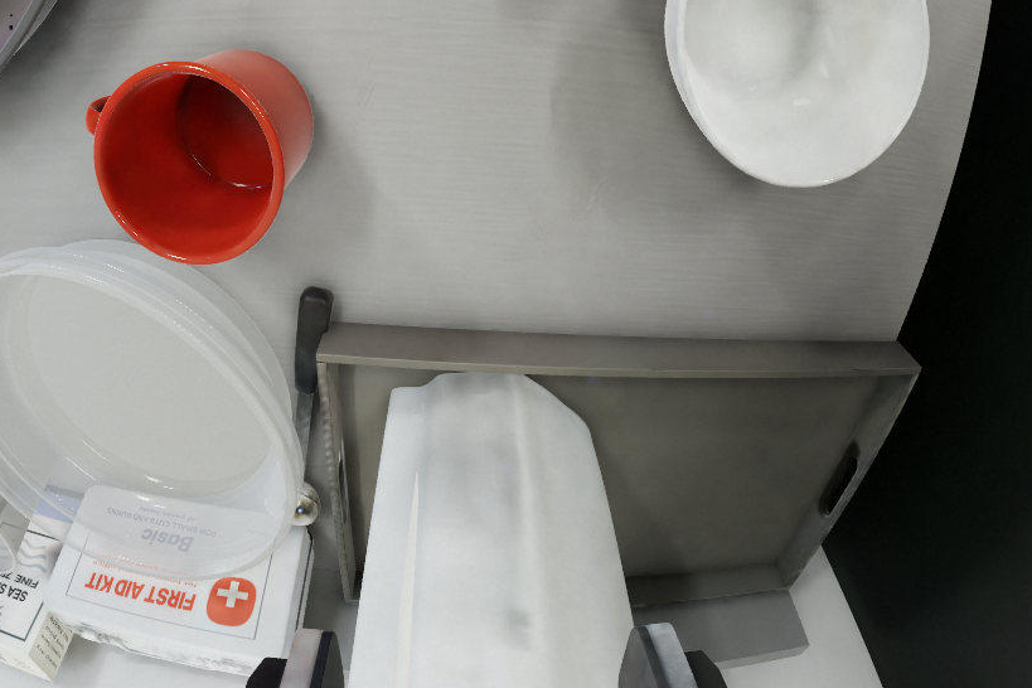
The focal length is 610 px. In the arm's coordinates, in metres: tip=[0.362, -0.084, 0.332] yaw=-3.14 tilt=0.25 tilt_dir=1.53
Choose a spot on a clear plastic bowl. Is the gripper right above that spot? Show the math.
Clear plastic bowl: at (145, 422)
Going straight down, the gripper lands at: (470, 184)
Offset right in the picture ≈ -0.225 m
Offset up in the picture ≈ -0.165 m
Picture right, in the arm's axes = (cos(yaw), sin(yaw)) = (cos(-3.14), sin(-3.14)) = (-1.000, -0.002)
Picture up, in the arm's axes = (-sin(yaw), cos(yaw)) = (0.002, -1.000)
Move = offset right * picture right + offset up * picture up = -0.225 * (-1.000, -0.002) + (-0.165) * (0.002, -1.000) = (0.225, 0.165) m
Goal = tip + move = (0.362, -0.084) + (0.225, 0.165) = (0.587, 0.081) m
Length of the move = sqrt(0.225^2 + 0.165^2) = 0.279 m
Lined up (within 0.02 m)? 0.279 >= 0.02, so no
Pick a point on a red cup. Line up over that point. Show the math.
Red cup: at (192, 189)
Going straight down, the gripper lands at: (470, 184)
Offset right in the picture ≈ -0.147 m
Offset up in the picture ≈ 0.007 m
Picture right, in the arm's axes = (cos(yaw), sin(yaw)) = (cos(-3.14), sin(-3.14)) = (-1.000, -0.002)
Picture up, in the arm's axes = (-sin(yaw), cos(yaw)) = (0.002, -1.000)
Move = offset right * picture right + offset up * picture up = -0.147 * (-1.000, -0.002) + 0.007 * (0.002, -1.000) = (0.147, -0.007) m
Goal = tip + move = (0.362, -0.084) + (0.147, -0.007) = (0.509, -0.091) m
Length of the move = sqrt(0.147^2 + (-0.007)^2) = 0.147 m
Lined up to begin with (within 0.02 m)? 0.147 >= 0.02, so no
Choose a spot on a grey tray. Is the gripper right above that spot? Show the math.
Grey tray: at (750, 446)
Going straight down, the gripper lands at: (470, 184)
Offset right in the picture ≈ 0.213 m
Offset up in the picture ≈ -0.196 m
Picture right, in the arm's axes = (cos(yaw), sin(yaw)) = (cos(-3.14), sin(-3.14)) = (-1.000, -0.002)
Picture up, in the arm's axes = (-sin(yaw), cos(yaw)) = (0.002, -1.000)
Move = offset right * picture right + offset up * picture up = 0.213 * (-1.000, -0.002) + (-0.196) * (0.002, -1.000) = (-0.213, 0.196) m
Goal = tip + move = (0.362, -0.084) + (-0.213, 0.196) = (0.149, 0.112) m
Length of the move = sqrt((-0.213)^2 + 0.196^2) = 0.289 m
Lined up (within 0.02 m)? 0.289 >= 0.02, so no
